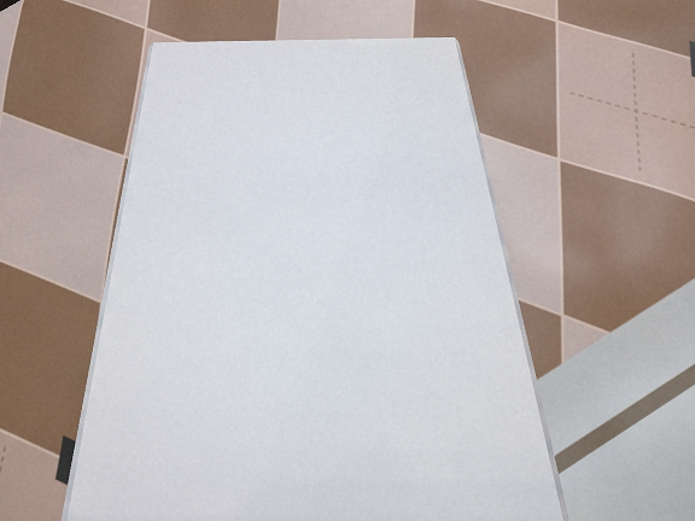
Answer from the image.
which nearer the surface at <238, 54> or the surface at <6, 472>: the surface at <238, 54>
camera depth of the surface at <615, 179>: 24.2 cm
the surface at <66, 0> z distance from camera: 28.1 cm
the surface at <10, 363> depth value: 24.4 cm
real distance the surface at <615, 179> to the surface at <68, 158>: 18.6 cm
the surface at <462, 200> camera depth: 9.4 cm
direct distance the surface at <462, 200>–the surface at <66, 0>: 24.0 cm
